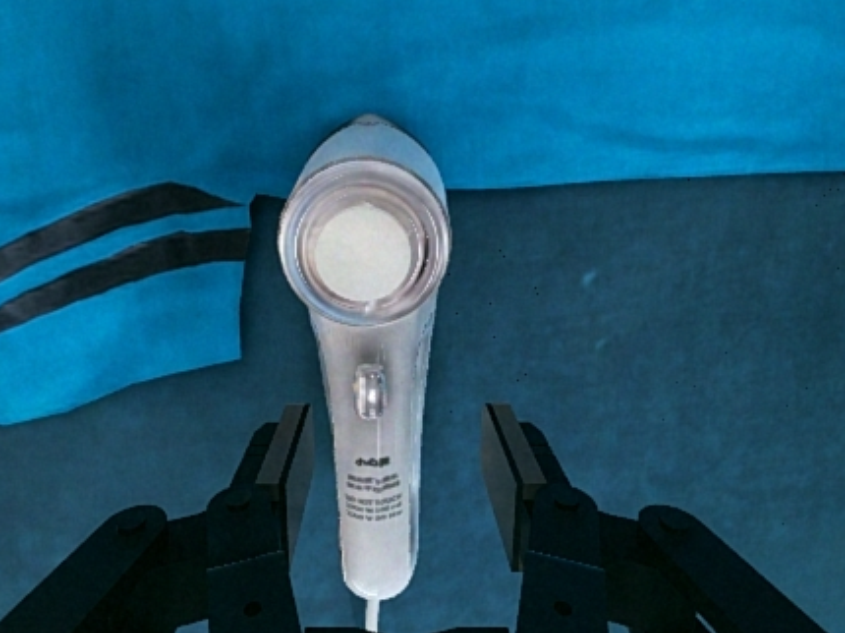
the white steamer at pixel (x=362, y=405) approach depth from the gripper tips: 4.0cm.
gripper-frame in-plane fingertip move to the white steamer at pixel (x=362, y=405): 1.2cm to the left, 1.2cm down.
